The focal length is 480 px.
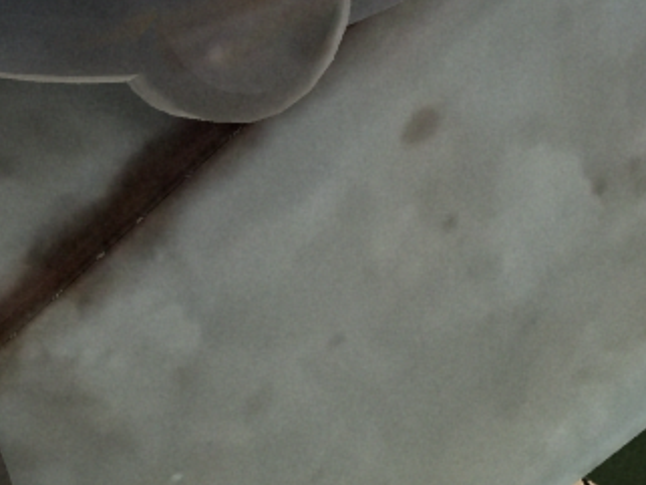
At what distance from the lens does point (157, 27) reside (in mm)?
66

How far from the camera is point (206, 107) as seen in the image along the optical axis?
0.242ft

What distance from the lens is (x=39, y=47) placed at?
0.063 metres

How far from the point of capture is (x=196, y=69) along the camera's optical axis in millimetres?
69

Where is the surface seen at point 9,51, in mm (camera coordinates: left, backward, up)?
(43, -62, 26)

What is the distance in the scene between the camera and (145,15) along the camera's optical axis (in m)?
0.065

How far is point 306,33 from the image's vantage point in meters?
0.075

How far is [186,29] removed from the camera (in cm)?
6.8

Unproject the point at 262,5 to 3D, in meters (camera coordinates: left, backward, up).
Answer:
(0.010, -0.072, 0.031)

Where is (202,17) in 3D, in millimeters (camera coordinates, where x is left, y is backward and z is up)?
(18, -68, 29)

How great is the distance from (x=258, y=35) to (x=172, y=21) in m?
0.012

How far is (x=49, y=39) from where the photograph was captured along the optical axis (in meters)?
0.062

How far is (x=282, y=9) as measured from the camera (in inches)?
2.87
